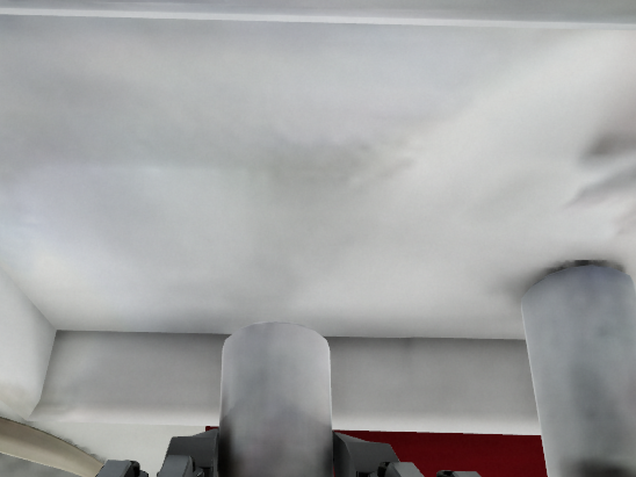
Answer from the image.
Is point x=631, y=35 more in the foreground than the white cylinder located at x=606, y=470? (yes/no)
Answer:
Yes.
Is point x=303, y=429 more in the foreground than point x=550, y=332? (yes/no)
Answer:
Yes.
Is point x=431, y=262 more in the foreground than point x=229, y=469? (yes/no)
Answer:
No.
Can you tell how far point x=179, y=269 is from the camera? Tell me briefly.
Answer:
244 millimeters or so.
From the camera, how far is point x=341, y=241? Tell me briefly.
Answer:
Estimated at 234 millimeters.
